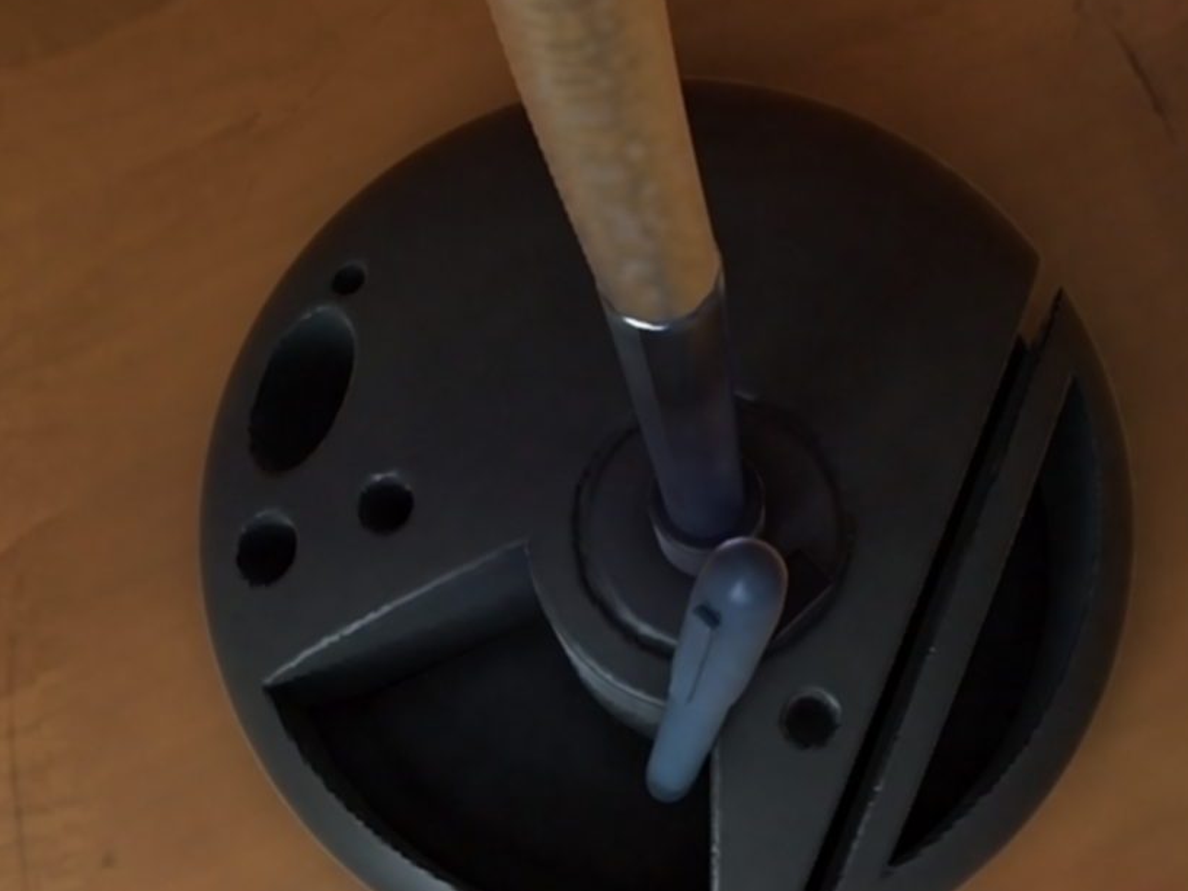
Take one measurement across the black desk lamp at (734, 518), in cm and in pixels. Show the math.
Real span ≈ 15.9 cm
Opposite edges: (273, 289), (1101, 701)
Span in the image = √((1101 - 273)² + (701 - 289)²) = 925 px
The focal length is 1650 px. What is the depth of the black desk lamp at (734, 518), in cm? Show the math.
Distance = focal length · real span / span in the image = 1650 · 15.9 / 925 = 28.4 cm
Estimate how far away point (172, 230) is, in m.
0.358
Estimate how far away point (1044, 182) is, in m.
0.348
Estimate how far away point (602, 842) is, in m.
0.306
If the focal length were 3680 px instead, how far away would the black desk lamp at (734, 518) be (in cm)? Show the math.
Distance = focal length · real span / span in the image = 3680 · 15.9 / 925 = 63.3 cm
